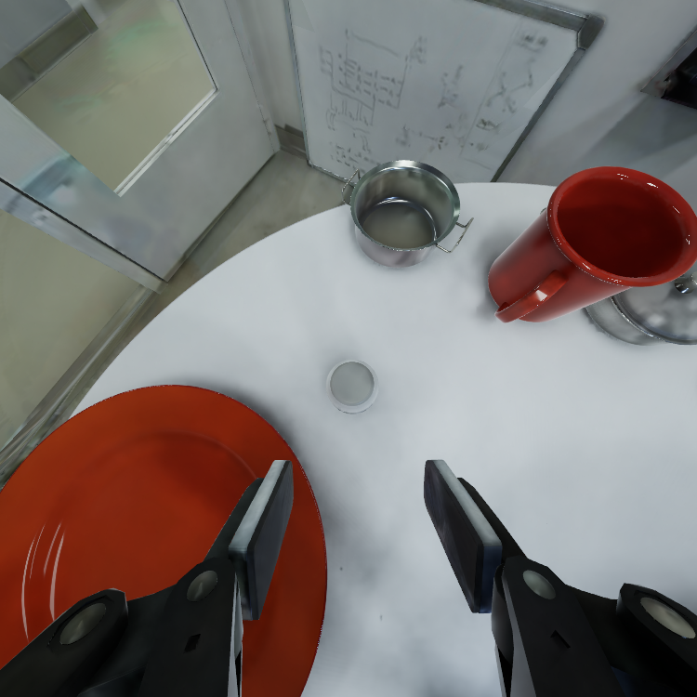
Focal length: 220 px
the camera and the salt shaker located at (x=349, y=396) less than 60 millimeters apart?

no

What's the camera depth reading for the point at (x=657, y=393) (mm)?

195 millimeters

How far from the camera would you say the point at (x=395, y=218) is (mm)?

242 millimeters

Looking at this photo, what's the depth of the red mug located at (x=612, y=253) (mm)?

180 millimeters

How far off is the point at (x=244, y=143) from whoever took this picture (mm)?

1053 millimeters

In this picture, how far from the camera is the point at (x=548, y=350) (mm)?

206 millimeters

